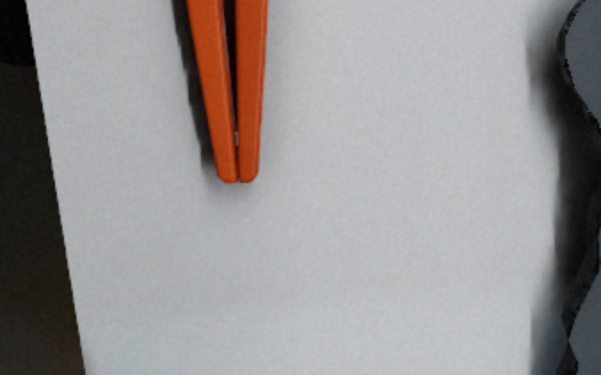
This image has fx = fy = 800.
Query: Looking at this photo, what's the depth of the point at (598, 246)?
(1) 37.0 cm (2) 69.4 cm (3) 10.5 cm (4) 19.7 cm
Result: 4
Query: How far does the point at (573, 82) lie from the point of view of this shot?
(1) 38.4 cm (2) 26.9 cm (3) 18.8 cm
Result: 3
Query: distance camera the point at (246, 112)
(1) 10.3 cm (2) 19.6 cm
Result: 2
